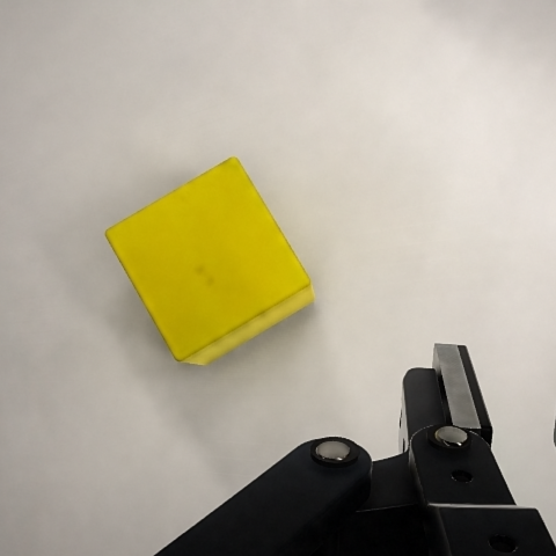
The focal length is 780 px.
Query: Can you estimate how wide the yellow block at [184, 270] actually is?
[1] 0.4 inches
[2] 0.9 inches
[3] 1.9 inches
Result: [3] 1.9 inches
